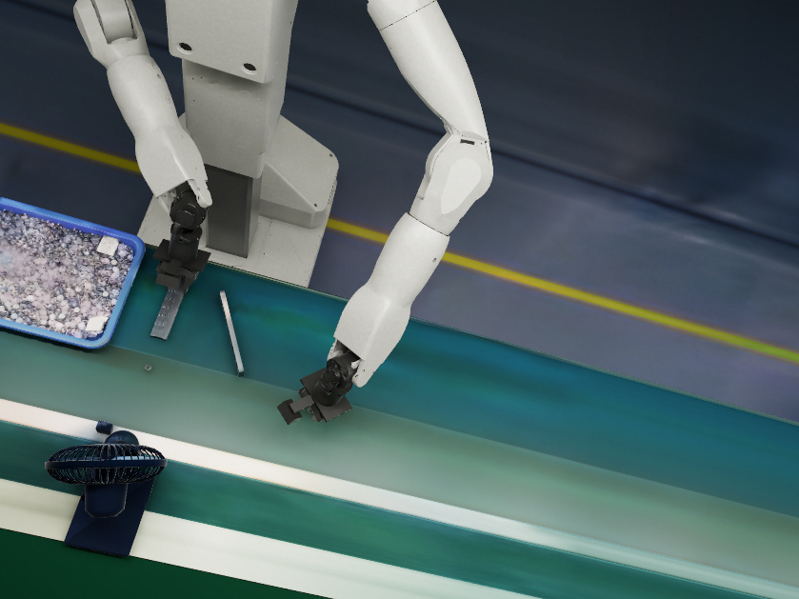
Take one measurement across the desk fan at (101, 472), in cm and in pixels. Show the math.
Real size ≈ 22.4 cm
Endpoints: (71, 545), (119, 430)
Apparent size = √((119 - 71)² + (545 - 430)²) = 125 px
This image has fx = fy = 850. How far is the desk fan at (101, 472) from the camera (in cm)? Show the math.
Distance from the camera = focal length · real size / apparent size = 850 · 22.4 / 125 = 152.3 cm
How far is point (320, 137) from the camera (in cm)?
301.4
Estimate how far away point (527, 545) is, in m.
1.840
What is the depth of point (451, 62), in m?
1.480
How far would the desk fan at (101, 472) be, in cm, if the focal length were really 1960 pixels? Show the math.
Distance from the camera = focal length · real size / apparent size = 1960 · 22.4 / 125 = 351.2 cm
